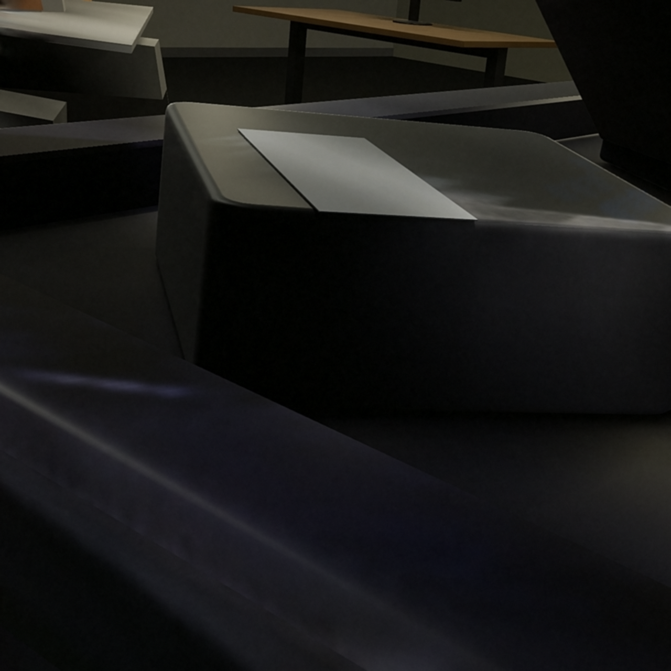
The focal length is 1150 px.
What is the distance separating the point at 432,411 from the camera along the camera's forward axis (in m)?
0.263

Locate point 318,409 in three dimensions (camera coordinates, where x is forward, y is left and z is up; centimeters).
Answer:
(25.6, 0.4, -1.6)

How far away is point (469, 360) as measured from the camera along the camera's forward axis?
0.256 m

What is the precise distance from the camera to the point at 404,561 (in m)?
0.161

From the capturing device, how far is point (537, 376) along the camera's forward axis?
0.859 feet

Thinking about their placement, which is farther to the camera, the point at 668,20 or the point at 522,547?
the point at 668,20

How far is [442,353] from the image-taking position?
0.833ft

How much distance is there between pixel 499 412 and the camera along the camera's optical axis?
267 mm

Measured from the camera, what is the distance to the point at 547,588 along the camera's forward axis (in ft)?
0.522

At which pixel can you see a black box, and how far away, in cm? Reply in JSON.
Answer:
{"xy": [355, 229], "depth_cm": 23.8}

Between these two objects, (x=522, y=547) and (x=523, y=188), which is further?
(x=523, y=188)

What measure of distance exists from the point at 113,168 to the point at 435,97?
223 millimetres

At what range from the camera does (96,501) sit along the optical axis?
0.176m

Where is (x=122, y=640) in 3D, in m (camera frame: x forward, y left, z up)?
(0.177, 0.033, -0.047)

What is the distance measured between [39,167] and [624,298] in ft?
0.606

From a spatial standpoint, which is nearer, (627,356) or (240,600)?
(240,600)

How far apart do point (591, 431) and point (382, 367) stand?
0.170 ft

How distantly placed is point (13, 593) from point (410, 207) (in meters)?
0.111
